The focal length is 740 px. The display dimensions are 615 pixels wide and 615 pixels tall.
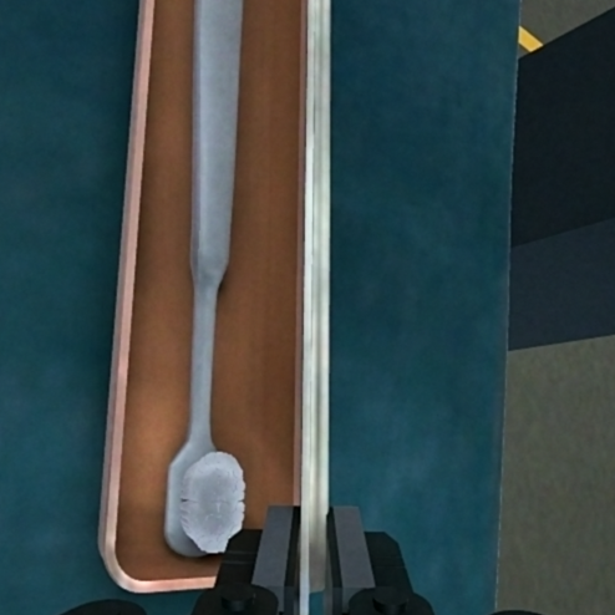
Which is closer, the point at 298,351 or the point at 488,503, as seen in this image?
the point at 298,351

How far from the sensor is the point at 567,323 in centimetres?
51.5

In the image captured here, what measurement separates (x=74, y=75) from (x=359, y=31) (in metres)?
0.113

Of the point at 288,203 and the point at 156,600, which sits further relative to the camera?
the point at 288,203

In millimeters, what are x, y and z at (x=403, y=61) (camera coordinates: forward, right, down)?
(278, 36, -93)

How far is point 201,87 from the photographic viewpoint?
0.208 meters

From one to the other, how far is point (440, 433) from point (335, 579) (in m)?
0.142

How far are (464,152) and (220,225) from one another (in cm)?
12.8

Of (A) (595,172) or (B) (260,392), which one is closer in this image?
(B) (260,392)

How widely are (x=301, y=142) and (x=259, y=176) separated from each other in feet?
0.058

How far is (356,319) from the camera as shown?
0.793 feet

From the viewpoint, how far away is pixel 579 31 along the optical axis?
0.443 meters

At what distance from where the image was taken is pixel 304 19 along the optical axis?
221 millimetres

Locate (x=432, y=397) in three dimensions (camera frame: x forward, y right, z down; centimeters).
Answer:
(25.6, 4.2, 3.1)

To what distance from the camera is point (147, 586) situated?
0.167m

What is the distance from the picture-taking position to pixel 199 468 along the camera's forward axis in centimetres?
18.0

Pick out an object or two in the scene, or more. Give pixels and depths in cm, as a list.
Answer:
- white toothbrush (194,516): 17.8 cm

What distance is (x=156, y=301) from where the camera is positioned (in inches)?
7.79
